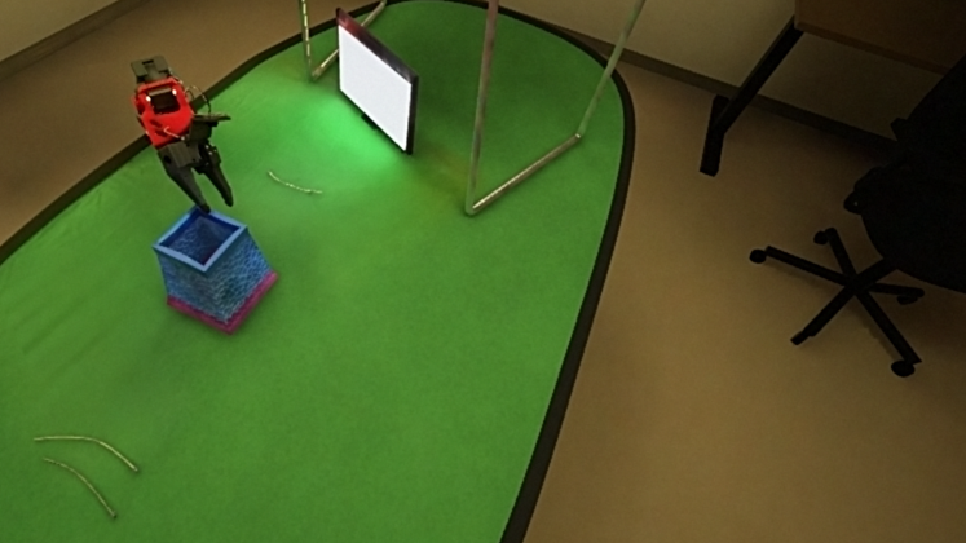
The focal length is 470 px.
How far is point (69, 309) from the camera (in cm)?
74.6
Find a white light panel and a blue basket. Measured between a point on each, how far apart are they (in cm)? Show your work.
White light panel: at (386, 91), depth ≈ 95.5 cm
Blue basket: at (223, 270), depth ≈ 67.3 cm
Offset across the image ≈ 41.8 cm
Depth offset = 95.5 - 67.3 = 28.2 cm
Straight-line distance = √(offset across the image² + depth offset²) = √(41.8² + 28.2²) = 50.4 cm
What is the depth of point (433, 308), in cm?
81.3
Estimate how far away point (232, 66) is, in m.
2.318
